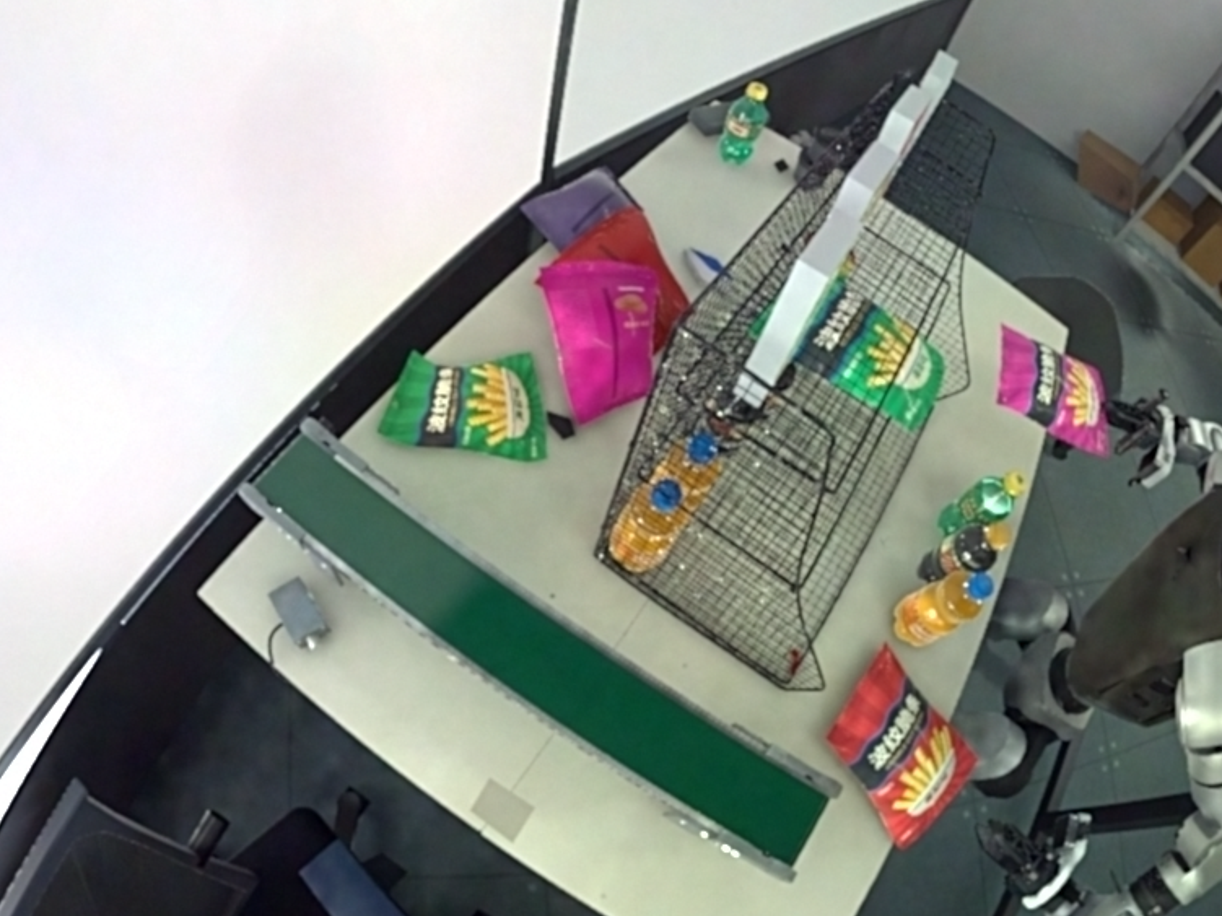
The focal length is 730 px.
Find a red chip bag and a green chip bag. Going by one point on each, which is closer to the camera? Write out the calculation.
Red chip bag: pixel (920, 752), depth: about 69.9 cm
Green chip bag: pixel (497, 417), depth: about 84.0 cm
Depths: 69.9 < 84.0
Answer: red chip bag
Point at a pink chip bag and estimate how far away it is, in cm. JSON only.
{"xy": [1032, 366], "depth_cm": 77.0}
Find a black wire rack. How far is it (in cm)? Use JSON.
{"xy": [785, 461], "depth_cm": 49.0}
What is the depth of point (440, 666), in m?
0.723
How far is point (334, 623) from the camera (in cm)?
72.5
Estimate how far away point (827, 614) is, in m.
0.808
